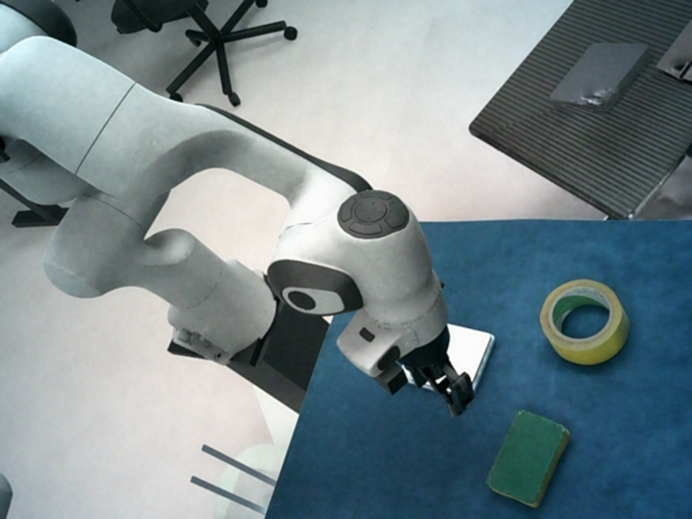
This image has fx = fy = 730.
The depth at the grey box at <601, 62> is 1.524 metres.
The distance from the camera to the surface at <369, 495> is 1.024 metres.
Of the surface at <453, 357> and the surface at <658, 70>, the one farther from the camera is the surface at <658, 70>.
The estimated depth of the surface at <563, 47> from the camera is 1.640 metres.
The actual distance between the surface at <563, 47> and the grey box at <601, 62> is close to 0.140 metres.
The surface at <276, 344> has a depth from the camera of 1.281 metres.
